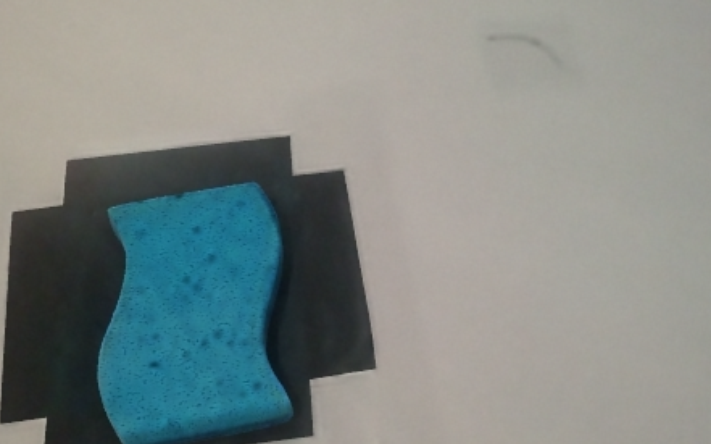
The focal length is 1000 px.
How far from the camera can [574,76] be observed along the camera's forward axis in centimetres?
50.5

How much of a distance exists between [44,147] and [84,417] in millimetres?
144

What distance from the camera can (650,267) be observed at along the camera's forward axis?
0.44 meters

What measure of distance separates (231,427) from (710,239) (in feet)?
0.75

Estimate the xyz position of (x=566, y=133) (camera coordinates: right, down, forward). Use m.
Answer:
(0.102, -0.043, 0.483)

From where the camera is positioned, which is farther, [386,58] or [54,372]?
[386,58]

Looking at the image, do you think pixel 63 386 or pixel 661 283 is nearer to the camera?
pixel 63 386

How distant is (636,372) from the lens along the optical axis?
1.338 feet

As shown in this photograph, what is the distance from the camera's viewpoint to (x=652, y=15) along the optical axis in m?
0.53

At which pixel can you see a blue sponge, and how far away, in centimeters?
(176, 273), 41.7 centimeters

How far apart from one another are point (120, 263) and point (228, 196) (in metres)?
0.06

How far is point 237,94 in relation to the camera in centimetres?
49.8

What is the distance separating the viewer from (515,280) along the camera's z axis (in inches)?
17.10

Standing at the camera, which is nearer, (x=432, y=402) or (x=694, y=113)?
(x=432, y=402)

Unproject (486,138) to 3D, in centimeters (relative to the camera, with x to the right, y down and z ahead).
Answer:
(6.3, -4.0, 48.2)

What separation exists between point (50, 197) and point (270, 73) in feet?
0.41

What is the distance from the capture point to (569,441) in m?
0.39

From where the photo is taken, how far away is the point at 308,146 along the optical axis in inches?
18.84
